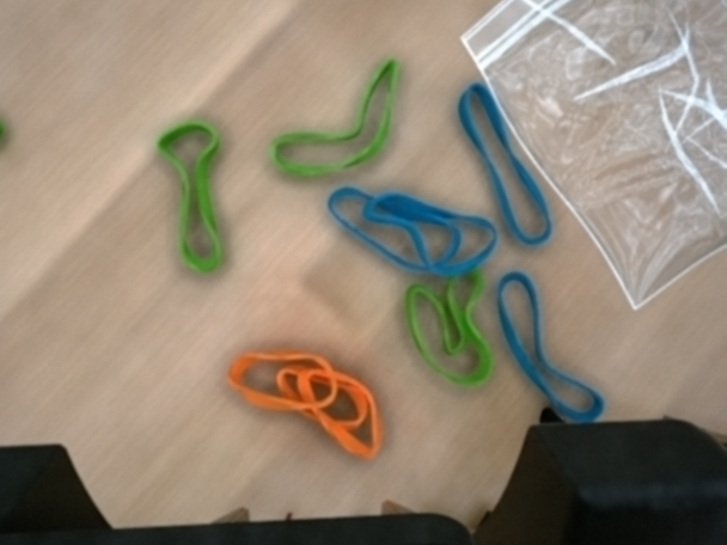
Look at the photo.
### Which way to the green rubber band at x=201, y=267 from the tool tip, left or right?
left

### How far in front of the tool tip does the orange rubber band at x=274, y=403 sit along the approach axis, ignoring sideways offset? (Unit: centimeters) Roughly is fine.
6 cm

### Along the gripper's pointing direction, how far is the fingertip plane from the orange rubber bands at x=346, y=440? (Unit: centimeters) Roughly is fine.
5 cm

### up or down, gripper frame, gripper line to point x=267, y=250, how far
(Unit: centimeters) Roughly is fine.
5 cm up

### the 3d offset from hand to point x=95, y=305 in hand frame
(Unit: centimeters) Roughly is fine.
10 cm to the left, 3 cm up, 9 cm forward

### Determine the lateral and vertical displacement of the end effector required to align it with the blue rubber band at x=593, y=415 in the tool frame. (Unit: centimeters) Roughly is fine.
13 cm to the right, 2 cm down

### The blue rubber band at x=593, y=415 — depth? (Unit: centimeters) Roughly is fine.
22 cm

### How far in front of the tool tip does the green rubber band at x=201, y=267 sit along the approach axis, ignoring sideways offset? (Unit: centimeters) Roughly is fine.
8 cm

